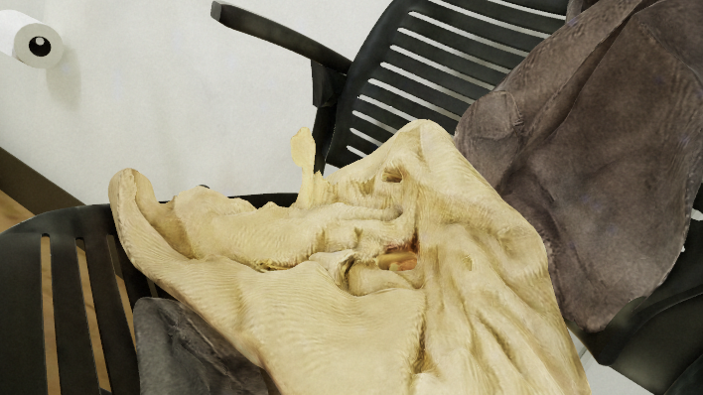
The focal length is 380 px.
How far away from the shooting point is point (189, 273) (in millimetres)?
328

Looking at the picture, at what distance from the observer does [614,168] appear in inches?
13.40

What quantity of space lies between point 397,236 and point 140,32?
2.648ft

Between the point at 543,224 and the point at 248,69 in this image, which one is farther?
the point at 248,69

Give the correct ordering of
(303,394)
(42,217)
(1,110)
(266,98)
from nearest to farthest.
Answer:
(303,394), (42,217), (266,98), (1,110)

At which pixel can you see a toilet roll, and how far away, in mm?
(8, 36), 848 mm

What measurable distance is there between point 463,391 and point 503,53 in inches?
16.15

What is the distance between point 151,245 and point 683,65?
47.4cm

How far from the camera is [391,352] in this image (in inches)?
10.09

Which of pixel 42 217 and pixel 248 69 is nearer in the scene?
pixel 42 217

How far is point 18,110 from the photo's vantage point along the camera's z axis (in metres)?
1.073

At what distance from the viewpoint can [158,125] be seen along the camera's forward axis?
0.879 m

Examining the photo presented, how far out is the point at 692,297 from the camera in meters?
0.272

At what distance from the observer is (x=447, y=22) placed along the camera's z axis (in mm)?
512

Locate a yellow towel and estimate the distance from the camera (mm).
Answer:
[315,301], 304 mm

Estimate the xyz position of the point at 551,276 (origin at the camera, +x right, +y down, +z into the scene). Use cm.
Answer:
(18.4, 7.3, 35.4)

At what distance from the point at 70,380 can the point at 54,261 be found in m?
0.127

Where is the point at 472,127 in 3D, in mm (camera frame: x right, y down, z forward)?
(133, -77, 423)

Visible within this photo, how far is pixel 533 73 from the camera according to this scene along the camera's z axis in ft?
1.206
